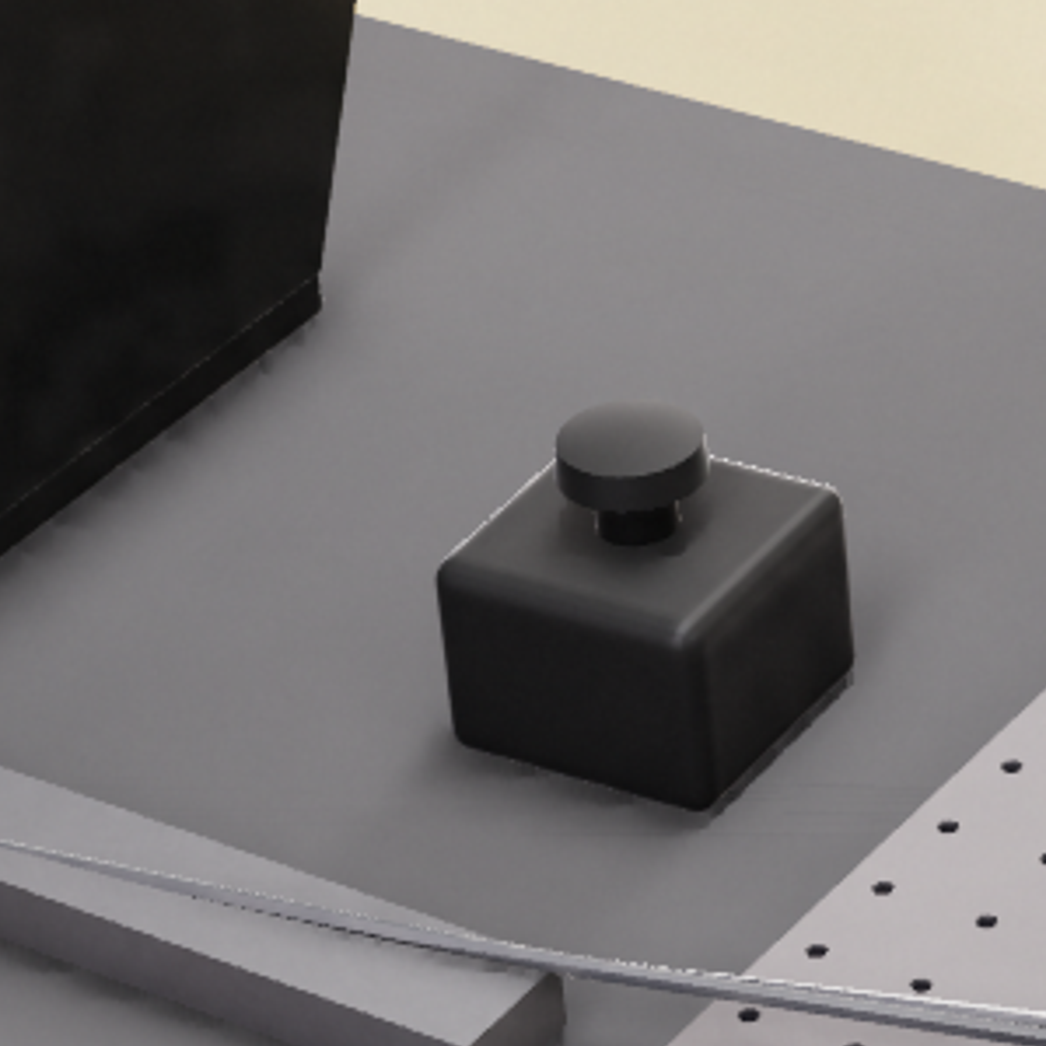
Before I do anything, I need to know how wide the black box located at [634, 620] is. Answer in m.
Approximately 0.09 m.
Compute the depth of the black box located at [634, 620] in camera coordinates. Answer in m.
Approximately 1.78 m.
